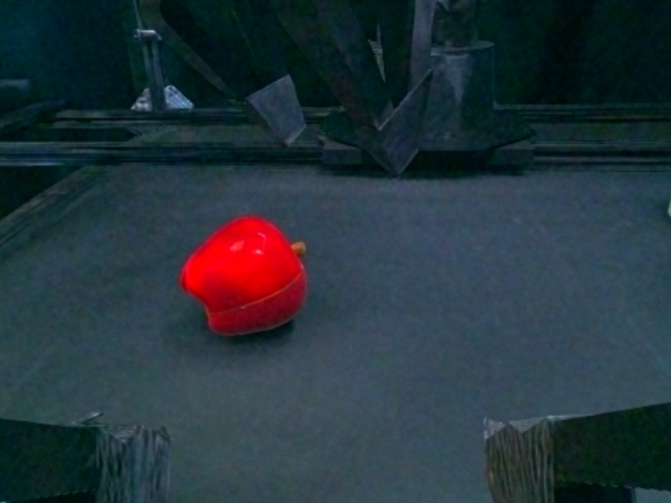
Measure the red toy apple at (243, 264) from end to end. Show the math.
True size ~ 5.0 cm
Opposite edges: (194, 297), (284, 238)
Size in pixels = sqrt((284 - 194)**2 + (297 - 238)**2) = 108 px
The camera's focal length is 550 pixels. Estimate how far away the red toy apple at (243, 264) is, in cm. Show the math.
Distance from the camera = focal length * true size / size in pixels = 550 * 5.0 / 108 = 25.5 cm
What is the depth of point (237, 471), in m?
0.20
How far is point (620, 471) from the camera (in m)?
0.07
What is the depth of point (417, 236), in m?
0.38
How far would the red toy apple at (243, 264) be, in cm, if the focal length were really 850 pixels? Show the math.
Distance from the camera = focal length * true size / size in pixels = 850 * 5.0 / 108 = 39.4 cm
